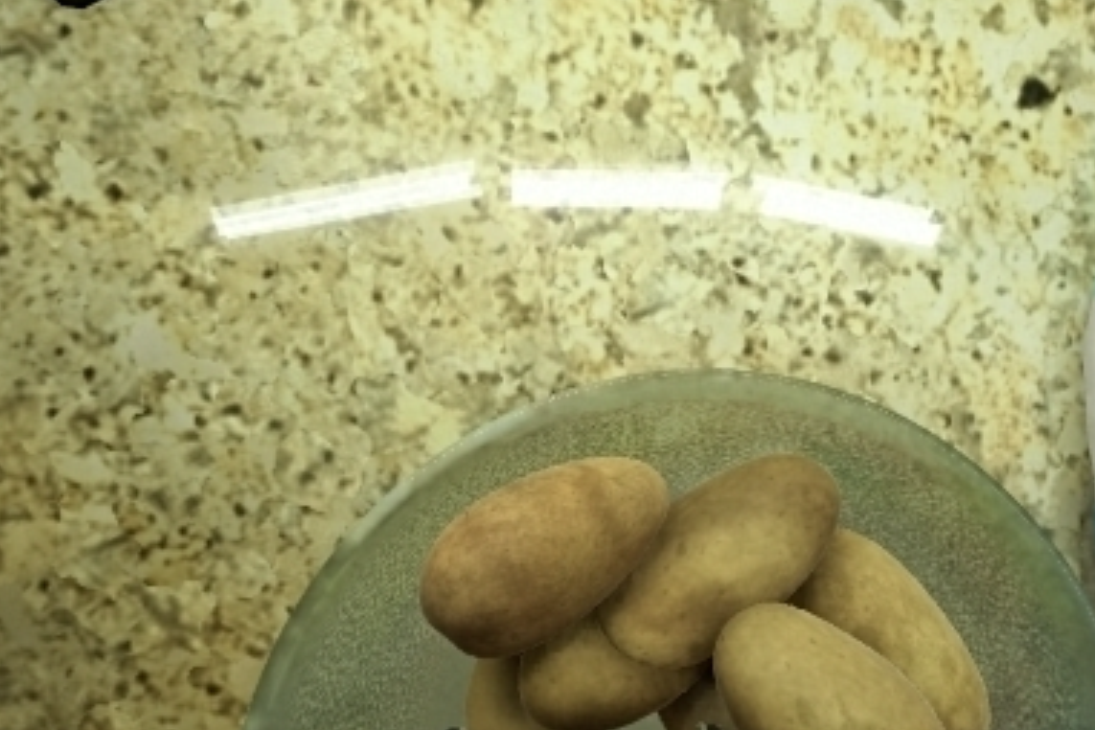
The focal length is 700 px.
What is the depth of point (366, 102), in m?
0.305
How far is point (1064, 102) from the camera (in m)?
0.336
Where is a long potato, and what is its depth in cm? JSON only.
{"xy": [541, 579], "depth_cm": 21.3}
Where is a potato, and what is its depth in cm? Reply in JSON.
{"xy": [696, 553], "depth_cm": 23.2}
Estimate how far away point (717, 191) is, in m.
0.320
